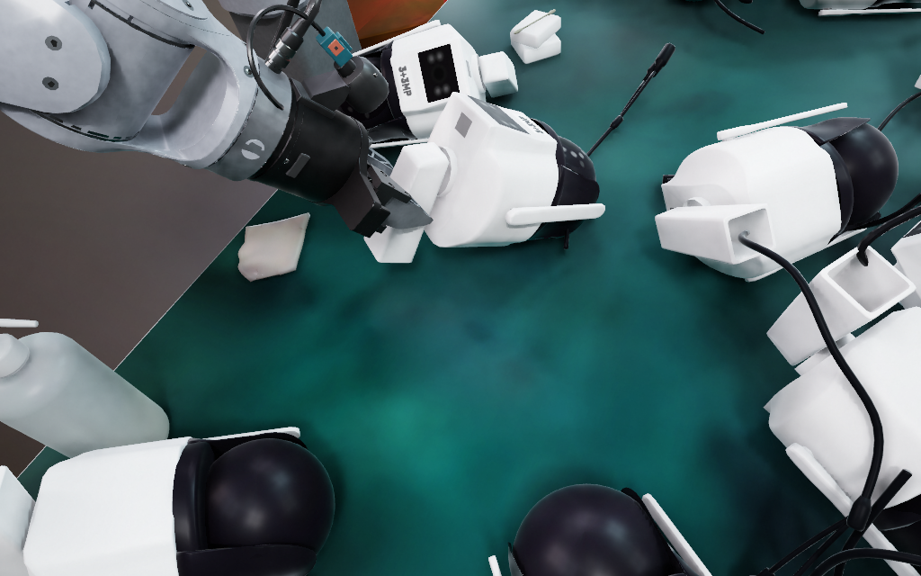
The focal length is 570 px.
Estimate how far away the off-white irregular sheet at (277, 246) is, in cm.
62.1
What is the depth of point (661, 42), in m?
0.74
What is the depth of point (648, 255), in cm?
54.1
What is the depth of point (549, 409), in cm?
46.3
